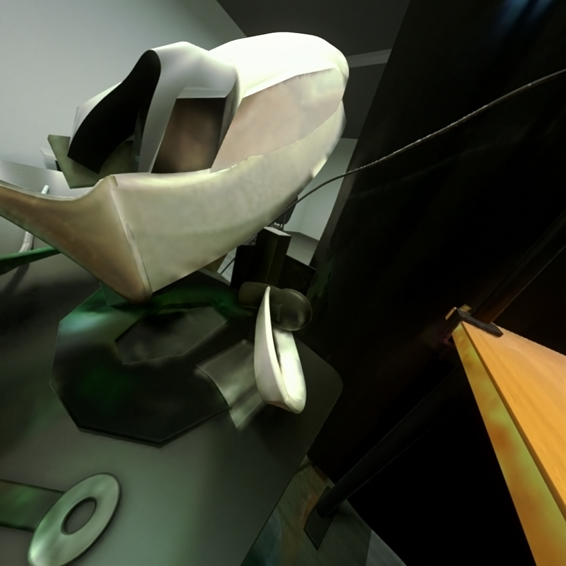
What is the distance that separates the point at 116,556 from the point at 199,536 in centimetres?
2.4

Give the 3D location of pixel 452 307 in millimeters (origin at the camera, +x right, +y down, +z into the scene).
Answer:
(385, 55, 396)

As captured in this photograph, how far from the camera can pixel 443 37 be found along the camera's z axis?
31.6cm

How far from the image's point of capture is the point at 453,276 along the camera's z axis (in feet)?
1.268

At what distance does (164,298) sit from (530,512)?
0.276 meters

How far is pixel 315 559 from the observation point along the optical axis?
0.549 metres

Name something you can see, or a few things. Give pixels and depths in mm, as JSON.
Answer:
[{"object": "white oval ring", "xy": [280, 384], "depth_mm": 69}, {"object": "white curved shell", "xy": [176, 207], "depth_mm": 60}]

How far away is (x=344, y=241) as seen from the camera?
47.8 cm

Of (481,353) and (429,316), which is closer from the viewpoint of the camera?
(481,353)

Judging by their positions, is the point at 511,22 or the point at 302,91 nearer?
the point at 302,91

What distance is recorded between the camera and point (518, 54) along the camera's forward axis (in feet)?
0.935

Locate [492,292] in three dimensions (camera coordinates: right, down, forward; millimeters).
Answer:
(342, 16, 284)

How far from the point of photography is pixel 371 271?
46.8cm

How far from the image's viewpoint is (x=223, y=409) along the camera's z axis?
9.3cm

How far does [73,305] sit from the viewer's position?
0.128 m

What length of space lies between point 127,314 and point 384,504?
967mm

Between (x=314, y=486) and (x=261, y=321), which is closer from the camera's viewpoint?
(x=261, y=321)

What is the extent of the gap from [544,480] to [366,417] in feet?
1.931
